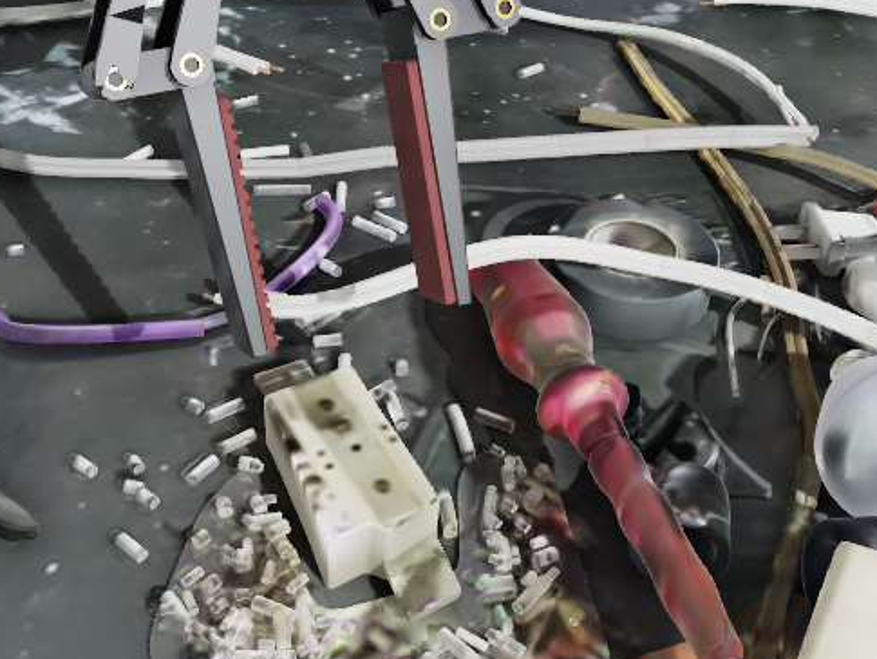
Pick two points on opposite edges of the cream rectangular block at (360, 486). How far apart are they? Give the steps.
True size ≈ 4.1 cm
Opposite edges: (296, 514), (416, 463)
Apparent size = sqrt((416 - 296)^2 + (514 - 463)^2) = 130 px
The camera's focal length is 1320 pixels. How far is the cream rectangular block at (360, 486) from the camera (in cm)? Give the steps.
Depth = focal length * true size / apparent size = 1320 * 4.1 / 130 = 41.6 cm
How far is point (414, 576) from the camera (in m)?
0.38
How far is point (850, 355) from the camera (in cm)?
45.0
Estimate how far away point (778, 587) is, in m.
0.38
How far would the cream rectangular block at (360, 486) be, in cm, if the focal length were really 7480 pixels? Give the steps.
Depth = focal length * true size / apparent size = 7480 * 4.1 / 130 = 235.9 cm
